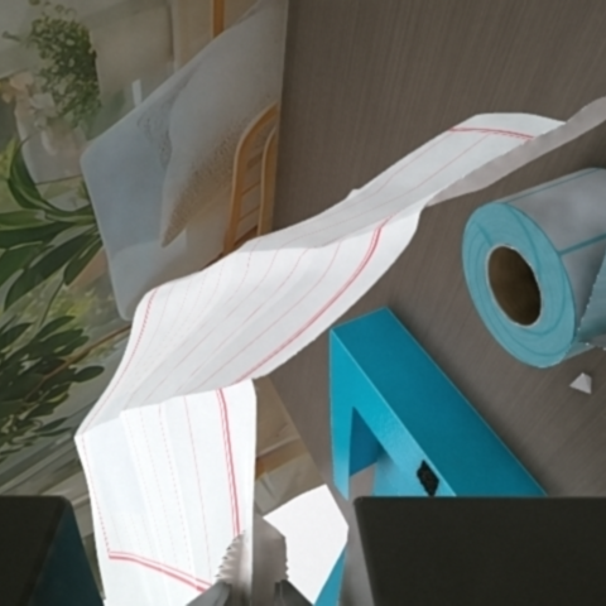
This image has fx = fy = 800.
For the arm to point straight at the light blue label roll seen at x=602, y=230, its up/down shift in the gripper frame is 0.03 m down.
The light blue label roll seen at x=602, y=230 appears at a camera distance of 0.37 m.
